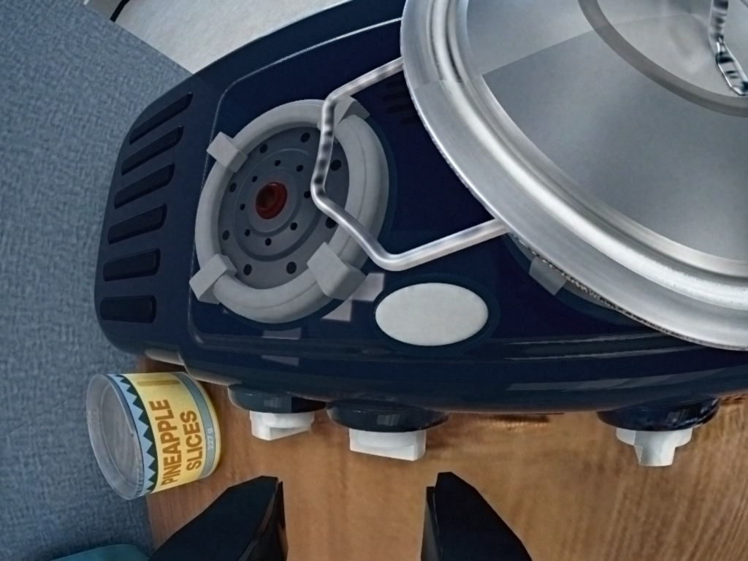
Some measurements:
Query: How far back from the lens is the white stove button located at (423,315) in m? Use a full sentence.
Result: The z-distance from the camera to the white stove button located at (423,315) is 0.088 m.
Query: Can u tell how long the white stove button located at (423,315) is
(Unit: m) Use a full sentence.
Result: The longest side of the white stove button located at (423,315) is approximately 0.029 m.
Query: Hey, how wide's the white stove button located at (423,315) in m? Use a full sentence.
Result: The white stove button located at (423,315) measures 0.016 m across.
Query: Camera-to-silver colander pot range in m? Use a full sentence.
Result: The distance from the camera to the silver colander pot is 0.048 m.
Query: How far is the silver colander pot located at (425,250) located from the white stove button located at (423,315) in m? Use a full sentence.
Result: Taking depth into account, the silver colander pot located at (425,250) and the white stove button located at (423,315) are 0.043 m apart.
